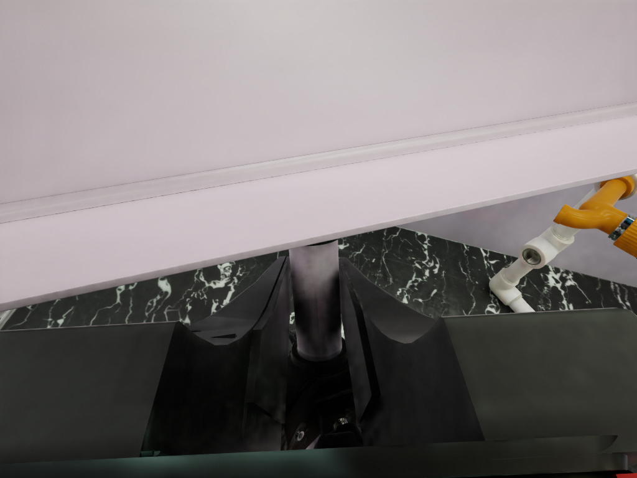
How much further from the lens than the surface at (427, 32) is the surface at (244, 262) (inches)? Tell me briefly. Around 20.0 inches deeper.
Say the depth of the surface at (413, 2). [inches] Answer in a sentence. It's about 2.9 inches away.
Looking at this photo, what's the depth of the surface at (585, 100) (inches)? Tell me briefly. About 3.6 inches.
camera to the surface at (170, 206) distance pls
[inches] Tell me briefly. Roughly 2.4 inches.
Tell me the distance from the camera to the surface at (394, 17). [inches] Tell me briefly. 2.9 inches, roughly.
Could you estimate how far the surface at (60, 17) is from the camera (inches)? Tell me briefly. 2.4 inches.
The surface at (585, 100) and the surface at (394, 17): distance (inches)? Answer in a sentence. My estimate is 2.3 inches.
